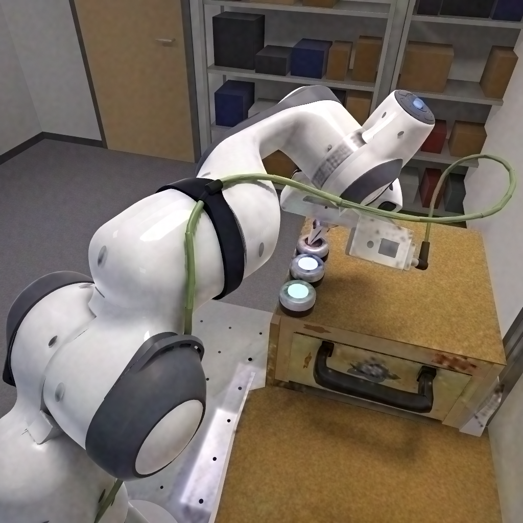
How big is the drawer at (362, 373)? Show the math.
Physical span ≈ 33.0 cm
Opposite edges: (290, 356), (457, 397)
Apparent span = √((457 − 290)² + (397 − 356)²) = 172 px
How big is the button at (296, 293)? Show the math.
Physical span ≈ 7.4 cm
Opposite edges: (295, 317), (298, 279)
Apparent span = √((298 − 295)² + (317 − 279)²) = 38 px
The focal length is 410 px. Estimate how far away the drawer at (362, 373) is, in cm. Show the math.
Depth = focal length × physical span ÷ apparent span = 410 × 33.0 ÷ 172 = 78.7 cm
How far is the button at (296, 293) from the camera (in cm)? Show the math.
Depth = focal length × physical span ÷ apparent span = 410 × 7.4 ÷ 38 = 79.8 cm
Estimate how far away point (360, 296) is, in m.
0.819
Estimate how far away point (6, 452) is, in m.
0.329
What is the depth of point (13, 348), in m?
0.367
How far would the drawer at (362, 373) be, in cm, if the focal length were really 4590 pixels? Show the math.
Depth = focal length × physical span ÷ apparent span = 4590 × 33.0 ÷ 172 = 880.6 cm
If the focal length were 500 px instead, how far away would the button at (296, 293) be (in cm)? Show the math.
Depth = focal length × physical span ÷ apparent span = 500 × 7.4 ÷ 38 = 97.4 cm
